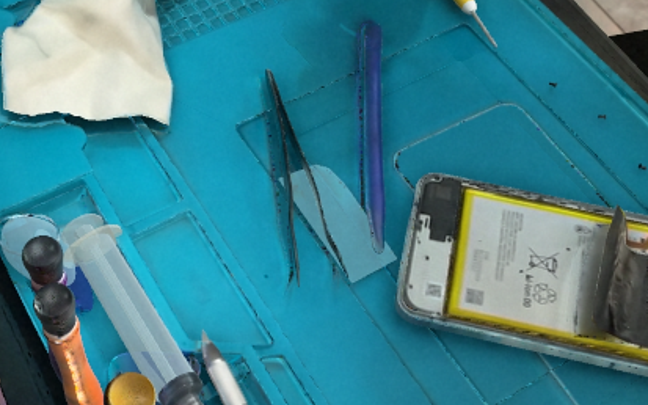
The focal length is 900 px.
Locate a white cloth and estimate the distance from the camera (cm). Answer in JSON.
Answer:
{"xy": [116, 55], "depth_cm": 42.7}

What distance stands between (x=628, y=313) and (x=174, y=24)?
0.260m

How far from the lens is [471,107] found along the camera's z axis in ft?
1.472

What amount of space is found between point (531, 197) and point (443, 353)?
0.086m

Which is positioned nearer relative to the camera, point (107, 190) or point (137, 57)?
point (107, 190)

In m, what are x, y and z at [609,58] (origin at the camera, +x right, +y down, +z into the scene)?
(0.148, -0.075, 0.477)

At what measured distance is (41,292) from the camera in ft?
0.770

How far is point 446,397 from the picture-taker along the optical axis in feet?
1.203

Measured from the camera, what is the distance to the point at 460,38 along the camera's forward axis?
475 mm

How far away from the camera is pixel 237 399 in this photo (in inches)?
13.51

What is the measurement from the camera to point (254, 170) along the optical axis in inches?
16.50

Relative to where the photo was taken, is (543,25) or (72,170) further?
(543,25)

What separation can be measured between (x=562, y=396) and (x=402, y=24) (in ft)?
0.685

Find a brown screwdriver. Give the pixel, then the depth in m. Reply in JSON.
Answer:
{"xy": [123, 393], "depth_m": 0.233}

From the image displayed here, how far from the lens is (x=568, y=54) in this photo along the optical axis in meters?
0.473

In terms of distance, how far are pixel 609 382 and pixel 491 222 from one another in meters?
0.081

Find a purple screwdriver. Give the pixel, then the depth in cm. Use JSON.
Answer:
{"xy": [50, 251], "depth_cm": 24.1}

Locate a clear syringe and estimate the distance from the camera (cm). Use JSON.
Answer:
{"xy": [105, 284], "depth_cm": 36.1}

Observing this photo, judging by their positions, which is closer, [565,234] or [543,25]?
[565,234]

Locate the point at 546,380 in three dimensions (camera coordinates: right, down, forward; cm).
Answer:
(9.0, 7.2, 37.4)

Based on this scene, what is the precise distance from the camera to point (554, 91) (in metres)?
0.458
